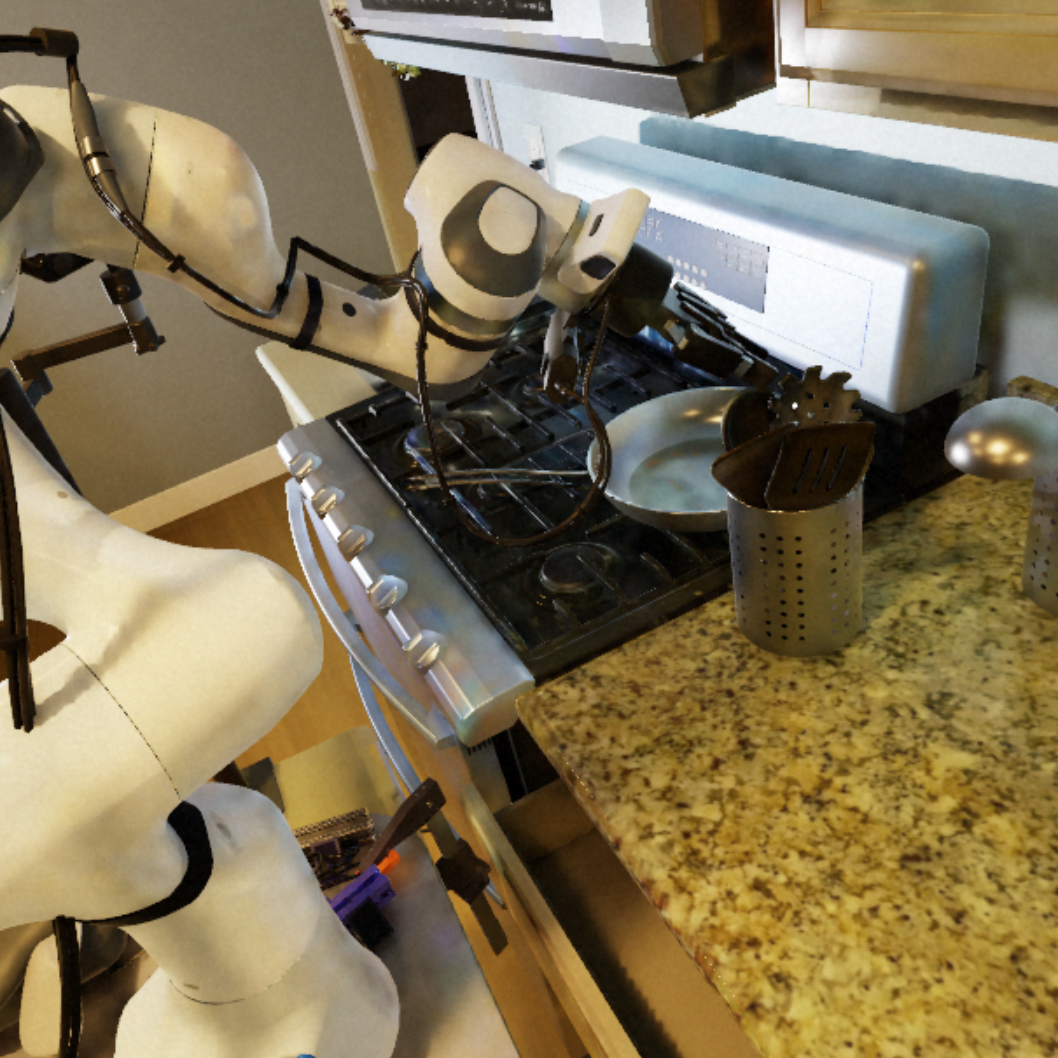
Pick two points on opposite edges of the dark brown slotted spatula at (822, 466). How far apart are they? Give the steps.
Actual size ≈ 7.6 cm
Endpoints: (774, 466), (865, 466)
Size in pixels = 865 - 774 = 91 px
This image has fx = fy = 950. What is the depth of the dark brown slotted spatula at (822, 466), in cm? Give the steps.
Depth = focal length × actual size / size in pixels = 950 × 7.6 / 91 = 79.3 cm
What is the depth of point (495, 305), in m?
0.728
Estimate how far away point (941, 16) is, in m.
0.573
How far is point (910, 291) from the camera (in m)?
0.929
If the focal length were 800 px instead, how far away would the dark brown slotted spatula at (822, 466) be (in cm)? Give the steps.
Depth = focal length × actual size / size in pixels = 800 × 7.6 / 91 = 66.8 cm
